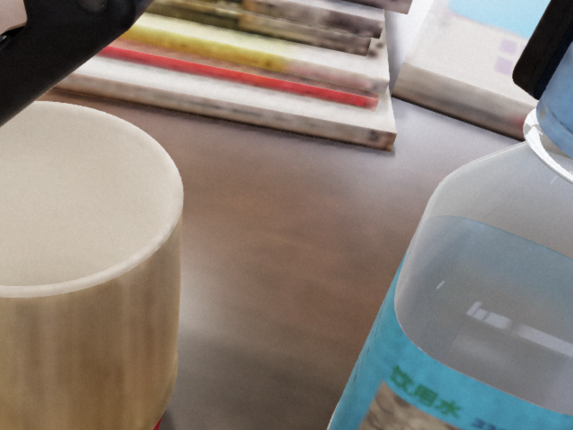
**Relative to pixel <36, 47>, how far back does the thin book at <373, 73> sit?**
11.3 inches

**Along the viewing direction, how far away is the beige cup at <14, 355>?**
6.1 inches

**what is distance of the red book at <156, 55> to the camera**
15.8 inches

**Need depth of pixel <222, 74> from the camera.**
16.0 inches

**What's the length of the vector from the thin book at <373, 73> to the red book at <156, 55>?**
5.3 inches

